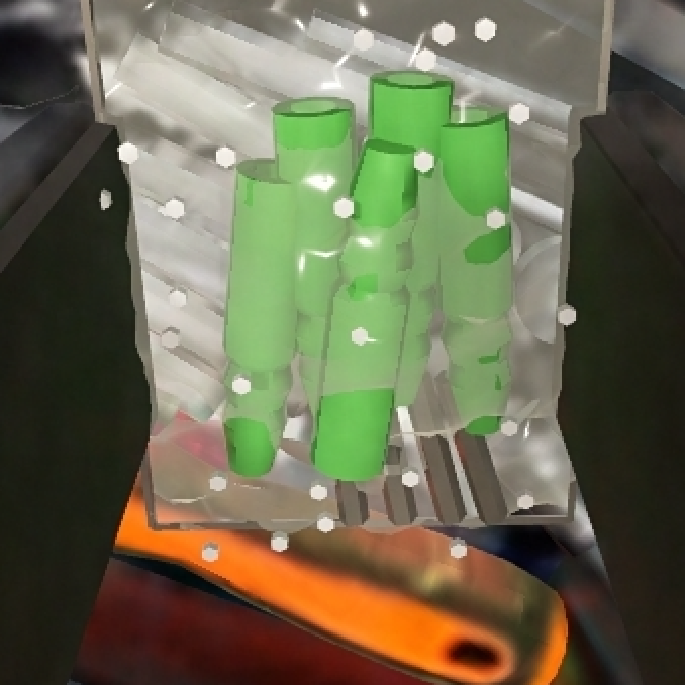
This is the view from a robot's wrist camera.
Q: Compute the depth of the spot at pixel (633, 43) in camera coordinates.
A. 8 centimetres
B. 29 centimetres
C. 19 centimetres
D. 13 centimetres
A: D
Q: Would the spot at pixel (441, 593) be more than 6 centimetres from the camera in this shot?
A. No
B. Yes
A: B
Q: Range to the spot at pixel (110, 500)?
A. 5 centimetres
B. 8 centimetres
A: B
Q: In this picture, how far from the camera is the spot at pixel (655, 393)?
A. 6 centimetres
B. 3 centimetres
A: A
